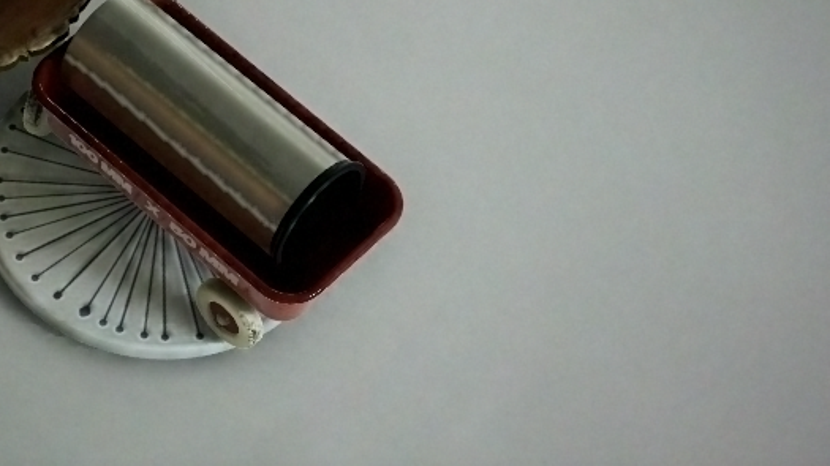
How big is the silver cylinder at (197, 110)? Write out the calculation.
Physical span ~ 8.7 cm
Endpoints: (89, 15), (334, 229)
Span in the image = sqrt((334 - 89)**2 + (229 - 15)**2) = 325 px
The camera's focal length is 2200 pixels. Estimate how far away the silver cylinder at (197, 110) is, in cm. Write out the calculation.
Distance = focal length * physical span / span in the image = 2200 * 8.7 / 325 = 58.9 cm
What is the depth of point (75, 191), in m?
0.624
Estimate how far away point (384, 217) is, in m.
0.586
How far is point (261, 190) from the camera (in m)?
0.567
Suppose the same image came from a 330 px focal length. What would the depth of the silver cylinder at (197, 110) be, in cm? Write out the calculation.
Distance = focal length * physical span / span in the image = 330 * 8.7 / 325 = 8.8 cm
